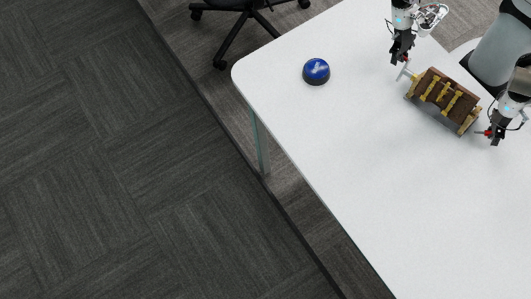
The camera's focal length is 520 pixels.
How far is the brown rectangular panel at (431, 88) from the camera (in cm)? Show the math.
Physical span ≈ 6.0 cm
Endpoints: (425, 85), (443, 95)
Span in pixels = √((443 − 425)² + (95 − 85)²) = 21 px
Depth = focal length × physical span / span in pixels = 520 × 6.0 / 21 = 148.6 cm
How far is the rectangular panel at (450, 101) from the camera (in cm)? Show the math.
Physical span ≈ 6.7 cm
Endpoints: (442, 96), (462, 110)
Span in pixels = √((462 − 442)² + (110 − 96)²) = 24 px
Depth = focal length × physical span / span in pixels = 520 × 6.7 / 24 = 145.2 cm
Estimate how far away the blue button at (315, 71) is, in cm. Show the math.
Physical span ≈ 8.4 cm
Endpoints: (302, 71), (330, 71)
Span in pixels = 330 − 302 = 28 px
Depth = focal length × physical span / span in pixels = 520 × 8.4 / 28 = 156.0 cm
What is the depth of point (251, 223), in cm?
219.4
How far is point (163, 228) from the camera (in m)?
2.210
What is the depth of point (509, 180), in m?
1.417
